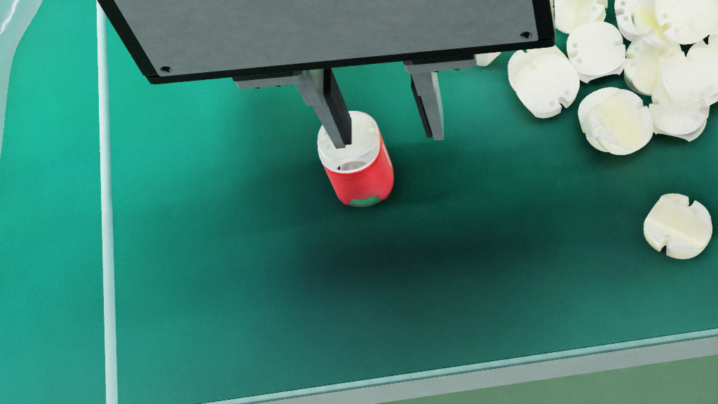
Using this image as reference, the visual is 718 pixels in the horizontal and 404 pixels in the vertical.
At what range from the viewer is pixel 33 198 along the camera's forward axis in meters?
0.747

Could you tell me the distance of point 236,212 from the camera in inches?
28.46

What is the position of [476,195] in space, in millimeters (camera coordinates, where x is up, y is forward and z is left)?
(3, 704, -52)

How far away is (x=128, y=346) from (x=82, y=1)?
18.8cm

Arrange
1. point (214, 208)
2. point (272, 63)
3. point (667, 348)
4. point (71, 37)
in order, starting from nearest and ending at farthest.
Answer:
point (272, 63), point (667, 348), point (214, 208), point (71, 37)

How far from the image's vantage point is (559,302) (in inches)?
26.56

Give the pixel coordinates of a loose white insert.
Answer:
(547, 90)

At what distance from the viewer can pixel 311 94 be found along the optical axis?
24.77 inches

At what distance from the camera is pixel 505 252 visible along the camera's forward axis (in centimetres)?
68.9

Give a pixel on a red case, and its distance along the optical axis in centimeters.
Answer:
(362, 190), 69.6 centimeters

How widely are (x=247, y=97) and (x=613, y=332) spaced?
207mm

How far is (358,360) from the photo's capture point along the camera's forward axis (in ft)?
2.233

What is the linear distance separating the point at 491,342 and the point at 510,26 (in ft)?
0.537

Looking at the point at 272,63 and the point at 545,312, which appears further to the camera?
the point at 545,312

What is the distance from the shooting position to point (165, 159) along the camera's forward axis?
0.742 meters

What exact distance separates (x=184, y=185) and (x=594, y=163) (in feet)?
0.612

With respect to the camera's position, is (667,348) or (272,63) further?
(667,348)

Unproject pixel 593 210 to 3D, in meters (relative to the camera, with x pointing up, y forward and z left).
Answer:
(-0.003, 0.690, -0.101)

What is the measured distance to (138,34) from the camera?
22.37 inches
